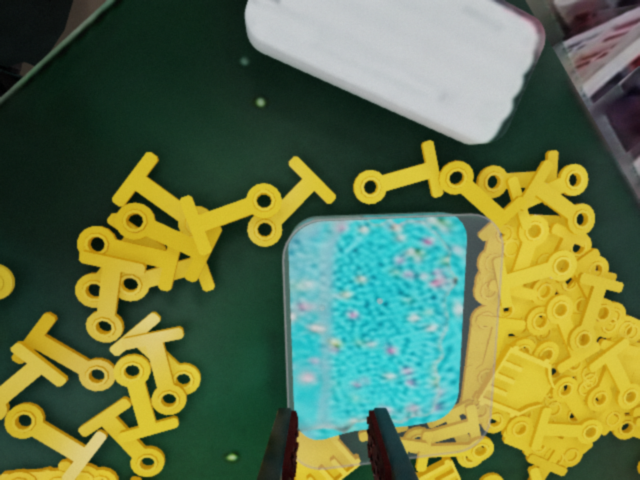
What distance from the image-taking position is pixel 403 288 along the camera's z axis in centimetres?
23.9

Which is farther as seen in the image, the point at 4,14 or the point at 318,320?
the point at 4,14

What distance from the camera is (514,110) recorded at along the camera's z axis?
0.703 ft

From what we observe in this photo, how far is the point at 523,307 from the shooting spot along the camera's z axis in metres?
0.261

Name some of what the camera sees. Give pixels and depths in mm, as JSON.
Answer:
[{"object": "yellow plastic toy", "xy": [144, 285], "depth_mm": 222}]

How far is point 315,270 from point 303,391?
78mm

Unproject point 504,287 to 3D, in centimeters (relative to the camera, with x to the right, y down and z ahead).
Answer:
(11.8, 3.0, 25.0)

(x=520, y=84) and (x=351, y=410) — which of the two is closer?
(x=520, y=84)

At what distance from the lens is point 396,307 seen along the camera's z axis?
240 mm

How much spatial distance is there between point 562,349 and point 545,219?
0.311 ft

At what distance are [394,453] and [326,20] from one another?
0.190m

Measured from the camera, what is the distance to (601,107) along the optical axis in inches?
39.75

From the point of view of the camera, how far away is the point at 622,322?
275 millimetres

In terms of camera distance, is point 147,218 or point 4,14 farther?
point 4,14

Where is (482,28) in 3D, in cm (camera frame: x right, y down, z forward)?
(8.5, -11.0, 20.3)

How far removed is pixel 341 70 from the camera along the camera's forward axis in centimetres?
19.7

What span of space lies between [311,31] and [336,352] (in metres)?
0.180

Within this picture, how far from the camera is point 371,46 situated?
0.646ft
